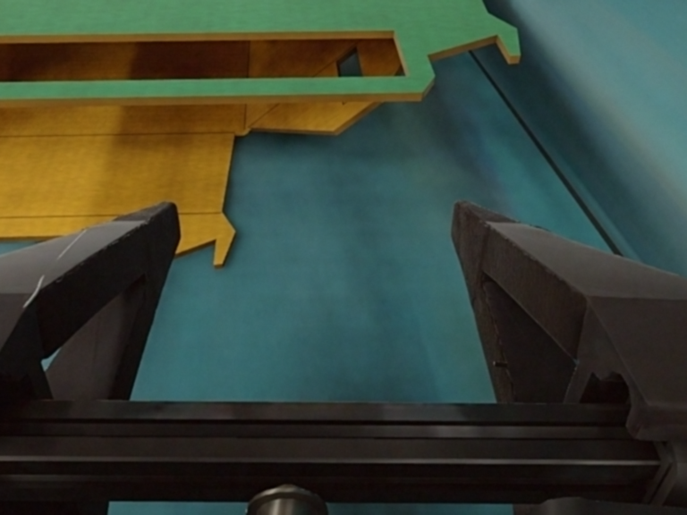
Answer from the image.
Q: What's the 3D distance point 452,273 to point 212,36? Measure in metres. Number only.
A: 0.117
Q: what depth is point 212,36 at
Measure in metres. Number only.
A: 0.197
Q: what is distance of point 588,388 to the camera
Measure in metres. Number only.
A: 0.099
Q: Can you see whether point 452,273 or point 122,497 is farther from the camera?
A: point 452,273
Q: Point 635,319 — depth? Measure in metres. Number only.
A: 0.094
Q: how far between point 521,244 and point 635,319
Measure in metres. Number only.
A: 0.035
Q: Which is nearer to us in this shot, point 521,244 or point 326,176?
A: point 521,244
